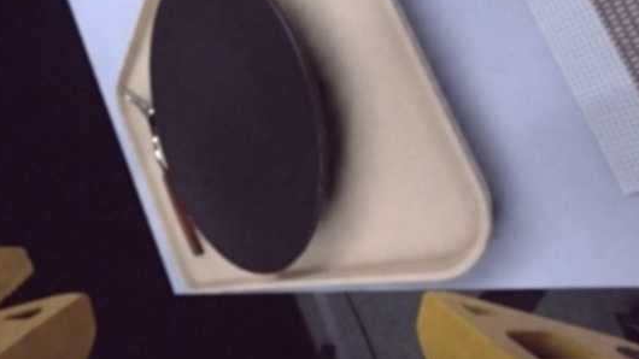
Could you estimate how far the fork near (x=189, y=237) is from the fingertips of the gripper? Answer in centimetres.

From the fingertips, the distance to the fork near (x=189, y=237) comes to 29.6 centimetres.

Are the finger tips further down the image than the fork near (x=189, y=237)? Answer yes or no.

Yes.

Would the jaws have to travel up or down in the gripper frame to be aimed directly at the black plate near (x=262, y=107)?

For pointing at the black plate near (x=262, y=107), the required vertical shift in the end effector's frame is up.

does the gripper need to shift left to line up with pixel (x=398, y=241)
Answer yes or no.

no

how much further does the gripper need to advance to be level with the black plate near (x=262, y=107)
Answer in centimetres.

Depth-wise, along the approach, the black plate near (x=262, y=107) lies in front of the fingers by 14.5 centimetres.

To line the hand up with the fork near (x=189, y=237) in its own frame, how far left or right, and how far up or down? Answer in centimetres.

The sideways and vertical offset from the gripper's axis to the fork near (x=189, y=237) is 8.0 centimetres to the left and 14.8 centimetres down.

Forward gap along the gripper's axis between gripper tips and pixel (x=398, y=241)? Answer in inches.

Only counting the approach direction, pixel (x=398, y=241) is forward of the fingertip plane by 3.0 inches.

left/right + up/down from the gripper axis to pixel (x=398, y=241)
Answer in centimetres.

The alignment correction needed for pixel (x=398, y=241) in the tool frame is 6.7 centimetres to the right and 3.6 centimetres down.

